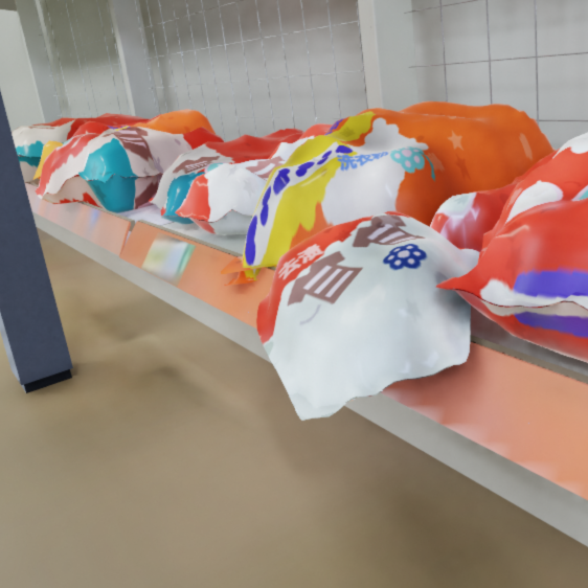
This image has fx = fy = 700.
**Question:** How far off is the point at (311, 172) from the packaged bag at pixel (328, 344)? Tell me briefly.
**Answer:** Straight line: 7.8 in.

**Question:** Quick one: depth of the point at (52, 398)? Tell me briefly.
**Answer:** 23.6 in.

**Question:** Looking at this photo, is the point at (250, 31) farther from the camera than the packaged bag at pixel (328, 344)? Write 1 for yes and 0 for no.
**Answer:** 1

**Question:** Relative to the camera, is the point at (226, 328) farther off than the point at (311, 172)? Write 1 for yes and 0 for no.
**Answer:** 1

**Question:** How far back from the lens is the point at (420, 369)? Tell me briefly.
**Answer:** The point at (420, 369) sits about 12.8 in away.

